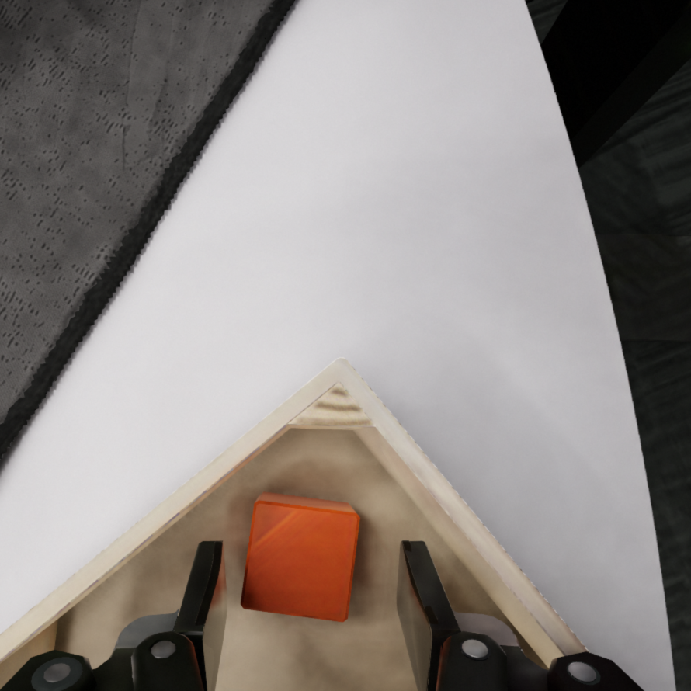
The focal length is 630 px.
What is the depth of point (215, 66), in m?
0.210
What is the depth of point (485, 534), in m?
0.138
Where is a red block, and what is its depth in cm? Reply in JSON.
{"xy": [299, 581], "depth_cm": 16.6}
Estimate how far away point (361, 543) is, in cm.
19.5
